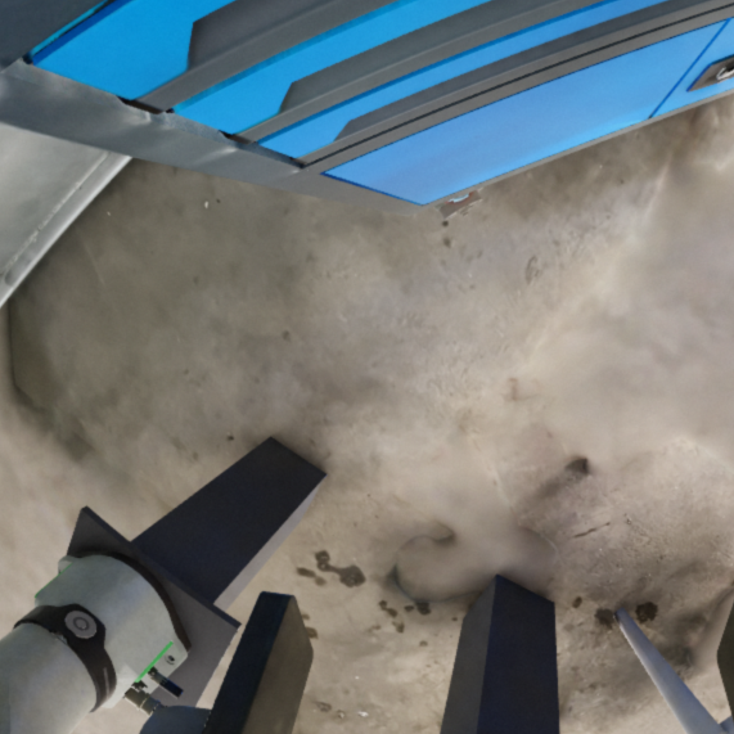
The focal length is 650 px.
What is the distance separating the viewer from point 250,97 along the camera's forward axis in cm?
29.6

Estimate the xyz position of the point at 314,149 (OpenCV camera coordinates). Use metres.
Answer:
(-0.040, -0.149, 0.435)

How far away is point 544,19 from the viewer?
1.017 feet

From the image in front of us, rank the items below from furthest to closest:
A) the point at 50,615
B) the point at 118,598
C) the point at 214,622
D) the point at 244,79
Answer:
1. the point at 214,622
2. the point at 118,598
3. the point at 50,615
4. the point at 244,79

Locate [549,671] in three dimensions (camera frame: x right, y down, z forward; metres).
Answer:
(0.267, 0.512, 0.959)

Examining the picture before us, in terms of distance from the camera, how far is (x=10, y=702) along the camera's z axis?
475 mm

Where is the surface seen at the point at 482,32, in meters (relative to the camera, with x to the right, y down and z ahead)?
(0.057, -0.177, 0.306)

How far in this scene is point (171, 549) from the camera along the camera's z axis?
2.720 ft

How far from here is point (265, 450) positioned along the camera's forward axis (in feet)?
3.921

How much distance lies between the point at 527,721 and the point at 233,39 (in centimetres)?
91.2

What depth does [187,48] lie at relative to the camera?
0.224 meters

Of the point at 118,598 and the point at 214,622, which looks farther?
the point at 214,622

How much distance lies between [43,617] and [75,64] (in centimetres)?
57.7

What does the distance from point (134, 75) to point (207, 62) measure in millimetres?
33

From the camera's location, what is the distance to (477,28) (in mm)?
299

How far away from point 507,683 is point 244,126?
0.868 meters

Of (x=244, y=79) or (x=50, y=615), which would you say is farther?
(x=50, y=615)

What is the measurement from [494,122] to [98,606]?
636 millimetres

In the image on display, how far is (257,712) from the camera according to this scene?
100 mm

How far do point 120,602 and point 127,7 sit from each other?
637mm

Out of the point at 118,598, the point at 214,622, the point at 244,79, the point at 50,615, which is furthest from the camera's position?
the point at 214,622

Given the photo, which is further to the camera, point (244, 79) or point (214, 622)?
point (214, 622)

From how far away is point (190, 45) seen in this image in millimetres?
233
